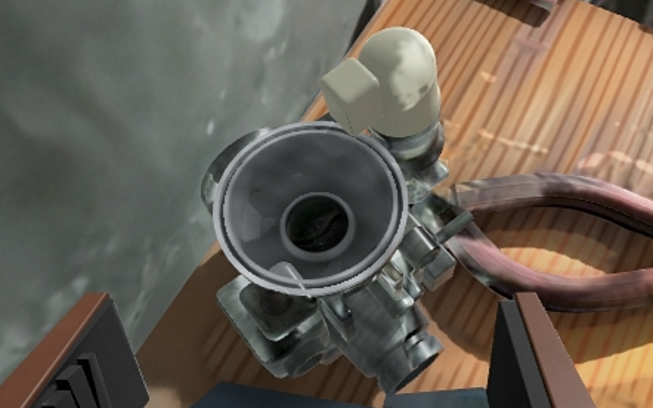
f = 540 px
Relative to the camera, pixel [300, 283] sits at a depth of 13.6 centimeters.
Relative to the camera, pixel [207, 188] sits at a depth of 19.2 centimeters.
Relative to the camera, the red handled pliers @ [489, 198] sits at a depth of 20.7 centimeters.
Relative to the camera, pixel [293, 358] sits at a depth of 15.7 centimeters.
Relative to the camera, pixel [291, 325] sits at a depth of 13.3 centimeters.
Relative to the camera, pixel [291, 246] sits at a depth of 15.5 centimeters.
